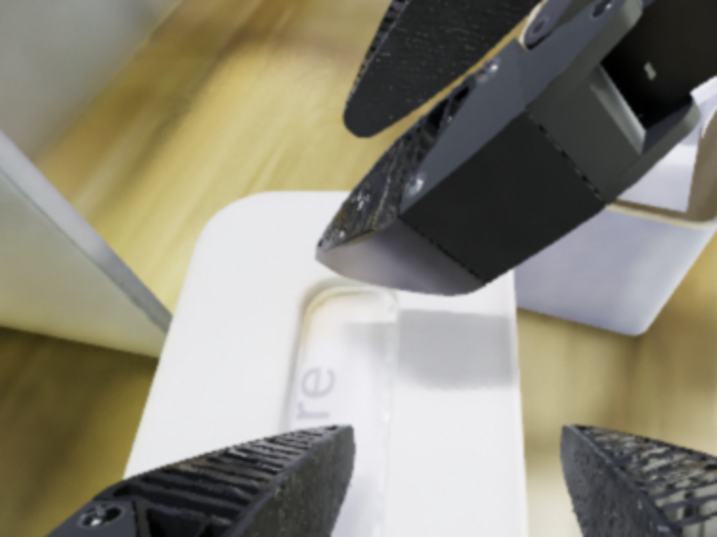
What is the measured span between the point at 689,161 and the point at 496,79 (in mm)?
153

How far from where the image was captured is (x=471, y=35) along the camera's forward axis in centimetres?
16.9

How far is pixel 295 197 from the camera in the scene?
207mm

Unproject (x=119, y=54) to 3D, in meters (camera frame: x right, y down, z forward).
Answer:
(-0.158, -0.142, 0.455)

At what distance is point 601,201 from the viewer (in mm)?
94

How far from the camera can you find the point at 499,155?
0.090 meters

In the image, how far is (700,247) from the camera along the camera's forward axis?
18.3cm

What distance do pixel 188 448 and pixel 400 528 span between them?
0.064 meters

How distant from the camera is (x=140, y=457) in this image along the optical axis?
15.1cm

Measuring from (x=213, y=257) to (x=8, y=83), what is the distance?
0.258 metres

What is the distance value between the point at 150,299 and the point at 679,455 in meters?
0.212

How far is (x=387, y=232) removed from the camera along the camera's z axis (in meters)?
0.106

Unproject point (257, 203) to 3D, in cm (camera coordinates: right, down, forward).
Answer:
(-3.2, -2.0, 20.8)

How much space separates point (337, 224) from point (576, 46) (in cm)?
7.1

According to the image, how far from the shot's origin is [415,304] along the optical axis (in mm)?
167

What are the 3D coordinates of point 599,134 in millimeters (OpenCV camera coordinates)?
(42, -22, 87)

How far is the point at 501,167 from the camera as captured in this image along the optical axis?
92mm
